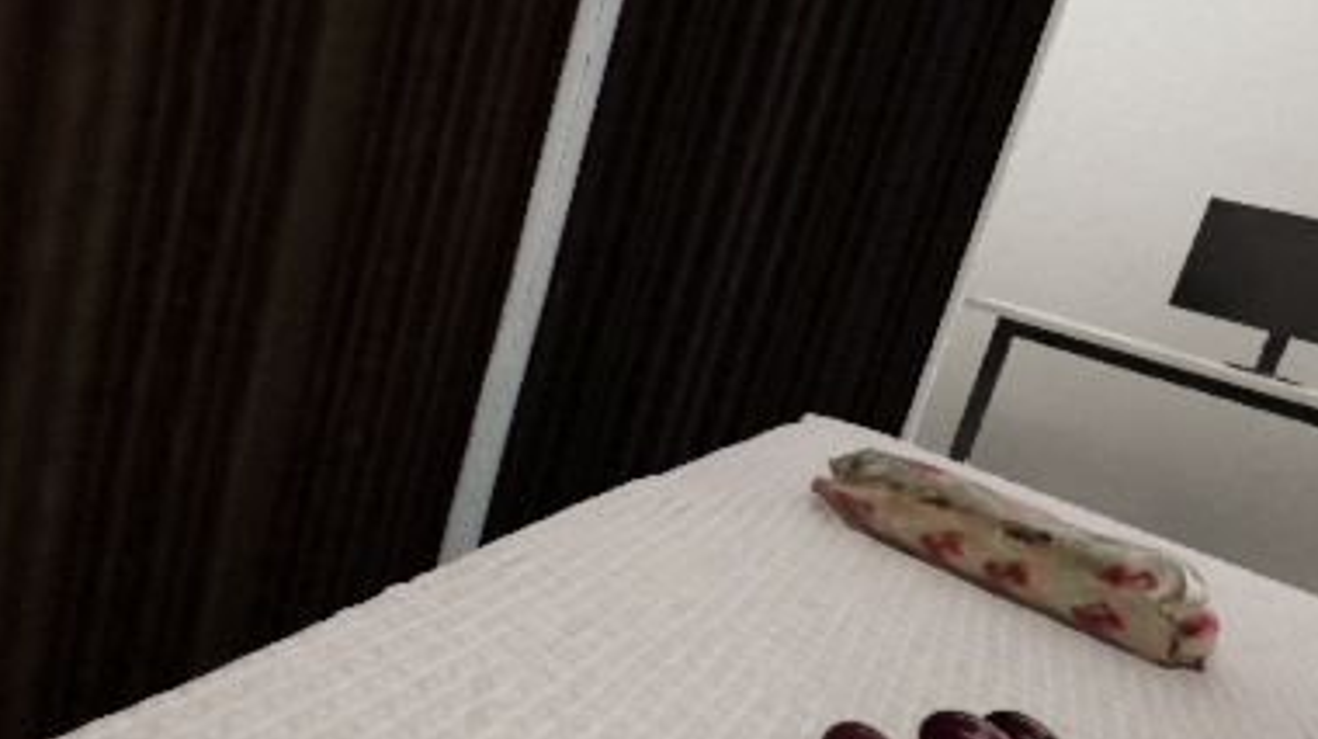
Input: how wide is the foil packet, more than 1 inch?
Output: yes
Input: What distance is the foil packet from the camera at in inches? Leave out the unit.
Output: 15.6
